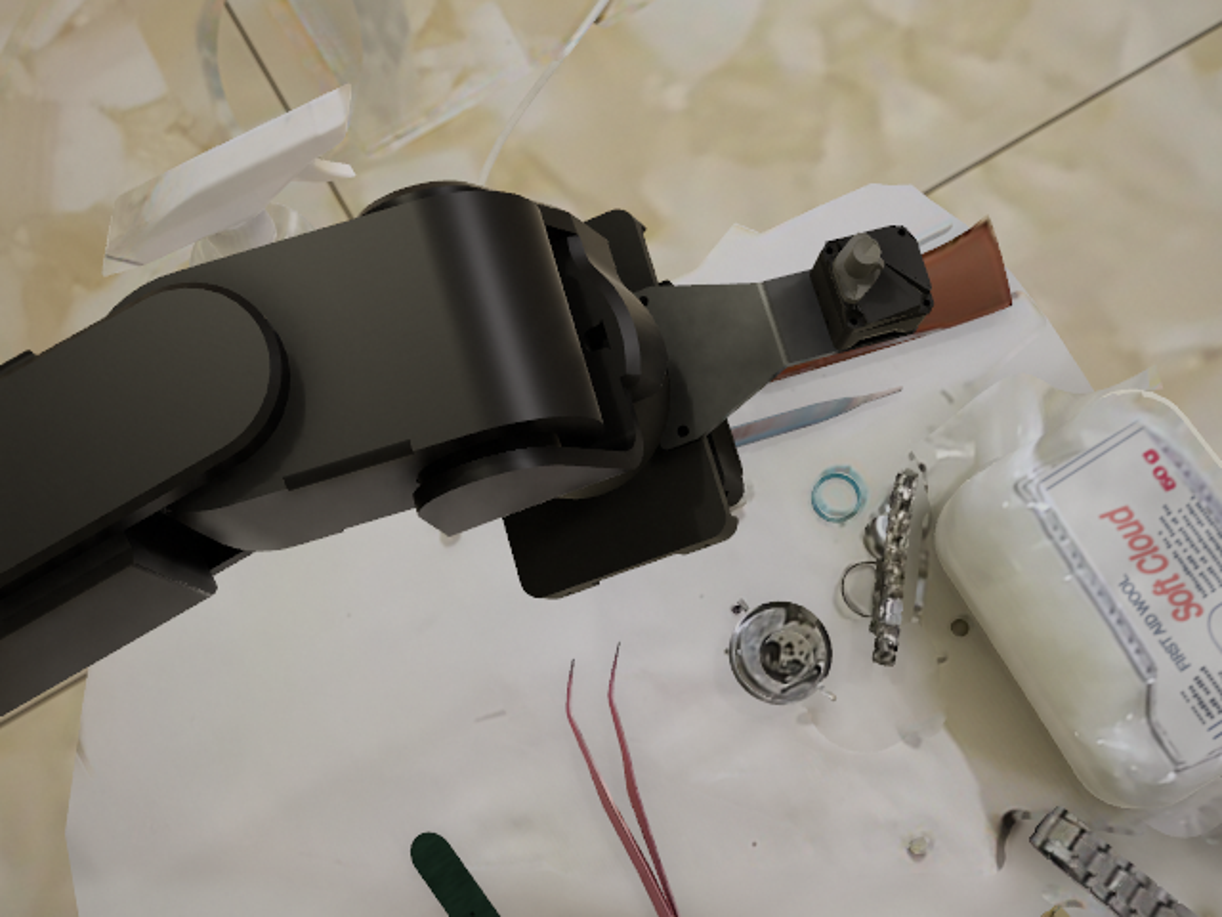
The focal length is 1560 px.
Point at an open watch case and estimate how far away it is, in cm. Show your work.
Location: (764, 660)
Edges: (725, 654), (832, 646)
Apparent span = √((832 − 725)² + (654 − 646)²) = 107 px
Actual span ≈ 3.7 cm
Depth = focal length × actual span ÷ apparent span = 1560 × 3.7 ÷ 107 = 53.9 cm
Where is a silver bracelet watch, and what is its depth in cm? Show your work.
Location: (1117, 887)
Edges: (1094, 899), (1126, 859)
Apparent span = √((1126 − 1094)² + (899 − 859)²) = 51 px
Actual span ≈ 1.7 cm
Depth = focal length × actual span ÷ apparent span = 1560 × 1.7 ÷ 51 = 52.0 cm
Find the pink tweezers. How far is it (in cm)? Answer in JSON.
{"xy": [659, 902], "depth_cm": 52.6}
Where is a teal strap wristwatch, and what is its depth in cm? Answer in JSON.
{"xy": [461, 900], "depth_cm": 53.2}
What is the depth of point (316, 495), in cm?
35.8
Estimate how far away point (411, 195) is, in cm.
36.8
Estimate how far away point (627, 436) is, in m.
0.394
